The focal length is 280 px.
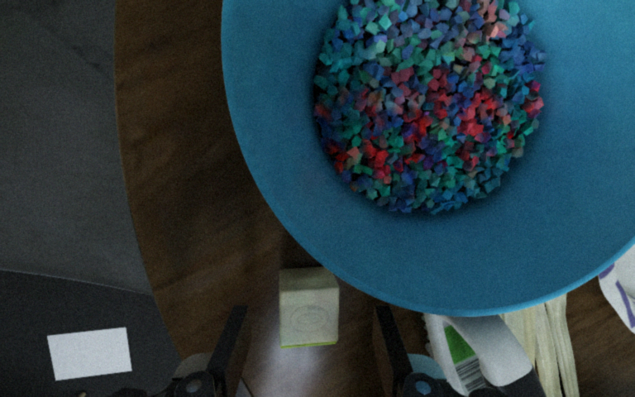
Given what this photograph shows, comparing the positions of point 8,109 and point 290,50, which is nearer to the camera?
point 290,50

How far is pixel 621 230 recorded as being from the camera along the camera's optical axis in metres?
0.109

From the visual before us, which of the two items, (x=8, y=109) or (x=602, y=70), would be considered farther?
(x=8, y=109)

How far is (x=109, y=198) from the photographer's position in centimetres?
76.1

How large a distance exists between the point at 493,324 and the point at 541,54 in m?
0.131

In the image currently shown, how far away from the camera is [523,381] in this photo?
0.110 meters

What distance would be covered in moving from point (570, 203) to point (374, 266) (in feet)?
0.315

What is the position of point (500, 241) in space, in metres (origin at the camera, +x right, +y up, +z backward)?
(0.084, -0.020, -0.128)

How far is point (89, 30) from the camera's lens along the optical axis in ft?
2.261

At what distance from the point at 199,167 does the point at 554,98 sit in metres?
0.185

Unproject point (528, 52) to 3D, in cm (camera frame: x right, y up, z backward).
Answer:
(10.5, 7.3, -13.9)

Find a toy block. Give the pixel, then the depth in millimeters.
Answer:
(317, 292), 133 millimeters

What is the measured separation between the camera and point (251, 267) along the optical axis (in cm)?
15.7

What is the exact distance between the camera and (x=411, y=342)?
0.579 ft

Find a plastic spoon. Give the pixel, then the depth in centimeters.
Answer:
(556, 317), 18.3 centimeters

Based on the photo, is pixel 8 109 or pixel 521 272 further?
pixel 8 109

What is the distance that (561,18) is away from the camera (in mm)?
132

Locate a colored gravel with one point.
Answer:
(465,106)

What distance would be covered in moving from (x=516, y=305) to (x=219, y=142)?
148 millimetres

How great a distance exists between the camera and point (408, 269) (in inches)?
4.49
